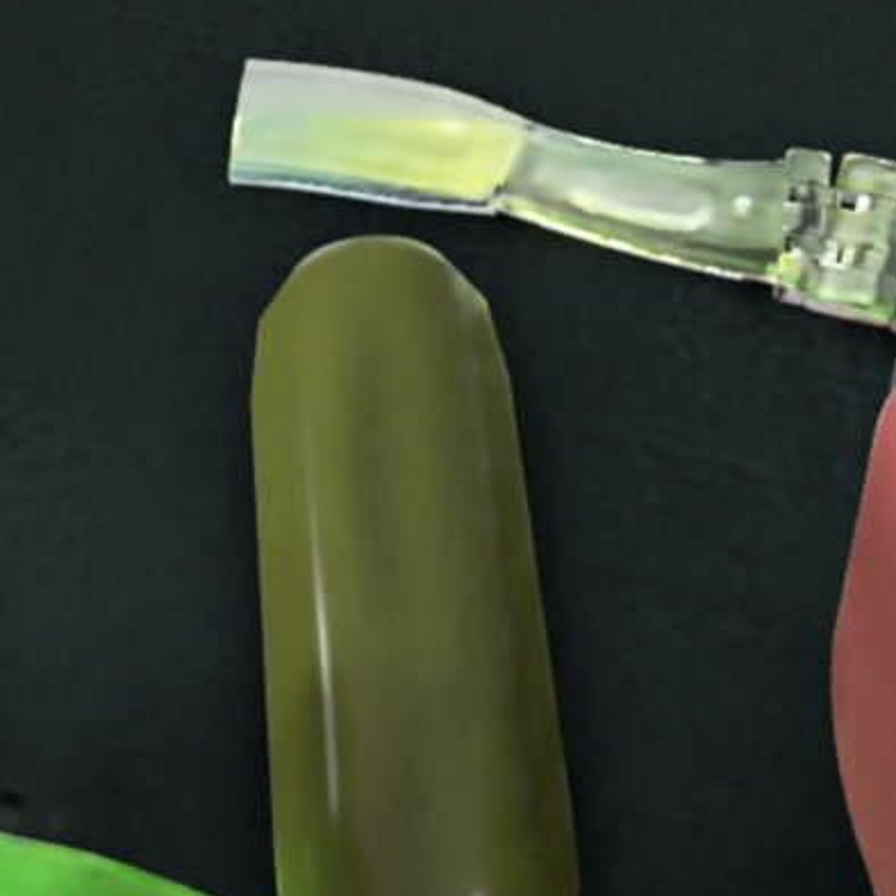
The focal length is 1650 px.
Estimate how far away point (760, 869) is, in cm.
13.8
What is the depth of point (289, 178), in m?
0.168
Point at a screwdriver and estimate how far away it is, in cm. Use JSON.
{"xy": [380, 455], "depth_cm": 13.1}
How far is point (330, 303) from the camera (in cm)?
13.8
